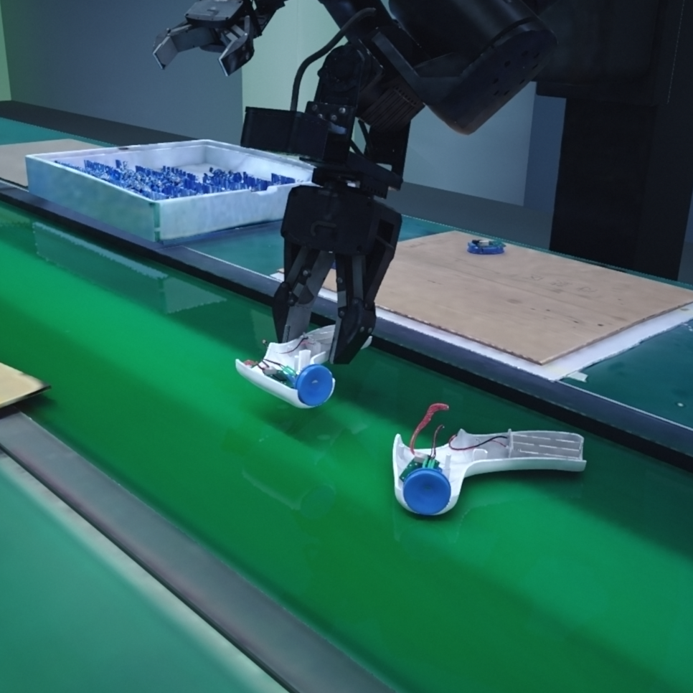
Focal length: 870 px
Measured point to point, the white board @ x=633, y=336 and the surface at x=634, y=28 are 50 cm apart.
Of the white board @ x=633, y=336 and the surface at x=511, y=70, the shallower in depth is the surface at x=511, y=70.
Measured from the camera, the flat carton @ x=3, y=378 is 70 cm away.
